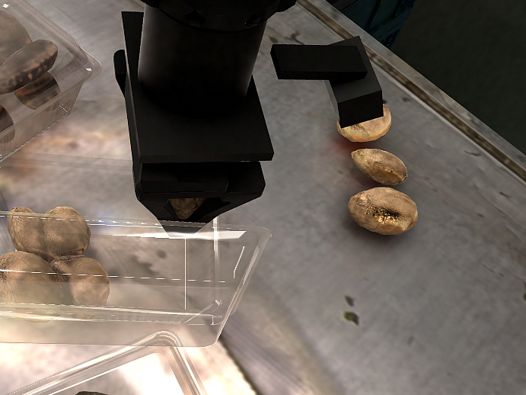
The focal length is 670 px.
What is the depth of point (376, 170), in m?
0.547
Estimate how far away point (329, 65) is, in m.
0.349
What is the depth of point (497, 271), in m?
0.544
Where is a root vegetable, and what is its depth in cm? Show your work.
Position in the image: (389, 165)
Endpoints: (351, 153), (407, 177)
Span in pixels = √((407 − 351)² + (177 − 153)²) = 61 px
Real span ≈ 4.9 cm
Depth = focal length × real span ÷ span in pixels = 670 × 4.9 ÷ 61 = 53.8 cm
